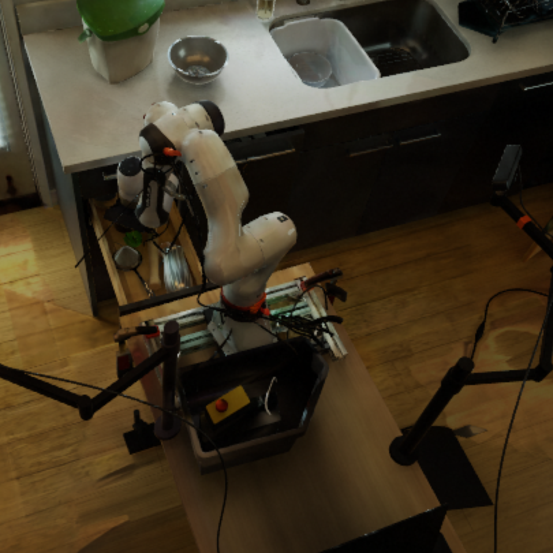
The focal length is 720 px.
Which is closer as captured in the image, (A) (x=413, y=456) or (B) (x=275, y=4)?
(A) (x=413, y=456)

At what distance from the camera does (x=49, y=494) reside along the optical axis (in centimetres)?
243.0

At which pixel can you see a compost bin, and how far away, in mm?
(112, 36), 2108 mm

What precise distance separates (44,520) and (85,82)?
1474mm

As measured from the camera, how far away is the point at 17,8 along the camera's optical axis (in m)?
2.29

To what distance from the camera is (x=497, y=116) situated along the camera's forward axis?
2.80 meters

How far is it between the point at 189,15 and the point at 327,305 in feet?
3.92

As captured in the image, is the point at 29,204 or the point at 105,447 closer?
the point at 105,447

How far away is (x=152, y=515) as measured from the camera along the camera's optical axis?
8.018 feet

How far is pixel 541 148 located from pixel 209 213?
196.7 centimetres

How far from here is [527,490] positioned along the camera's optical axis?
8.831 ft

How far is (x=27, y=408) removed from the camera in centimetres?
258.9

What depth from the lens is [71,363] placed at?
106.85 inches

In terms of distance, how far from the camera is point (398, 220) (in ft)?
10.34

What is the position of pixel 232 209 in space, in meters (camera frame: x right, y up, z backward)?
(-0.101, 0.154, -1.644)

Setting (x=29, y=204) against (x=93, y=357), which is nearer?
(x=93, y=357)

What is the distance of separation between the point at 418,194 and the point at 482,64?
2.053 feet

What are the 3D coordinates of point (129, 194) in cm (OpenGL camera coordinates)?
(-43.7, 24.3, -209.3)
